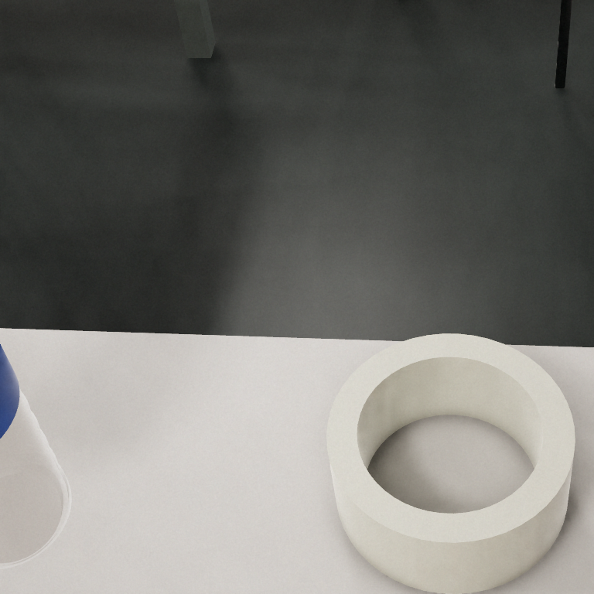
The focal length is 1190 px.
Please estimate how far the surface at 403,121 lies from the white tape roll near 505,541. Use meters. Number only. 1.37
Guess how far the white tape roll near 505,541 is from the lens. Use meters. Number only. 0.48
Of the surface at 582,407 and the surface at 6,5, which one is farther from the camera? surface at 6,5
